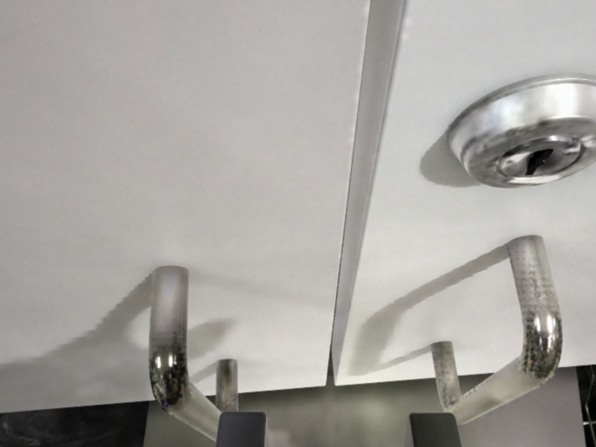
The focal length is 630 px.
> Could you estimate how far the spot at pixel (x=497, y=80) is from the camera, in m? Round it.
It's 0.08 metres away.
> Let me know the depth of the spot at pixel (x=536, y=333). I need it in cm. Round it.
It's 13 centimetres away.
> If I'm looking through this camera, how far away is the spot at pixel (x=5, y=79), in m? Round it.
The depth is 0.08 metres.
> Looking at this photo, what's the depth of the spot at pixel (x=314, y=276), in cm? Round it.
The spot at pixel (x=314, y=276) sits about 15 centimetres away.
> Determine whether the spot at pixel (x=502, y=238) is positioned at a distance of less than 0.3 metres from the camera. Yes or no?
Yes.
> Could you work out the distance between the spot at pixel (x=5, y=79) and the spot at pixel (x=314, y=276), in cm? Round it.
Looks like 9 centimetres.
